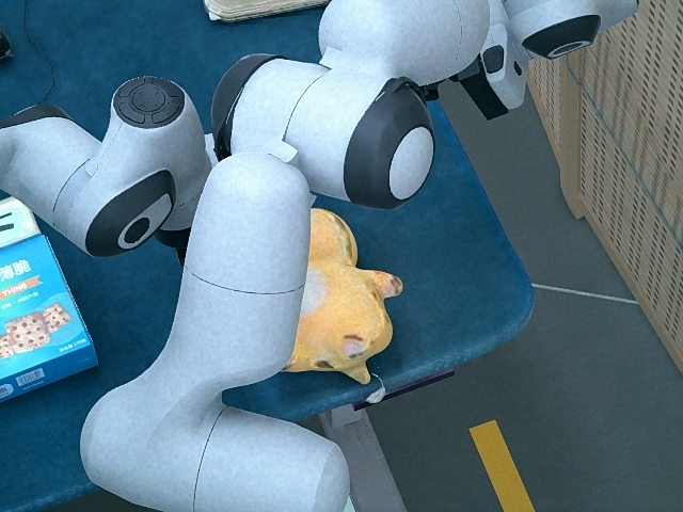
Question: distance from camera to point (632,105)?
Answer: ~278 cm

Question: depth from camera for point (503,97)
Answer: ~213 cm

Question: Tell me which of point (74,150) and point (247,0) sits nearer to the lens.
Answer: Point (74,150)

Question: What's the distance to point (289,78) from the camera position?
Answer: ~177 cm

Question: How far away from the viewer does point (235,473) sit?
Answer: ~177 cm

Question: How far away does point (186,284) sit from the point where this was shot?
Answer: ~175 cm

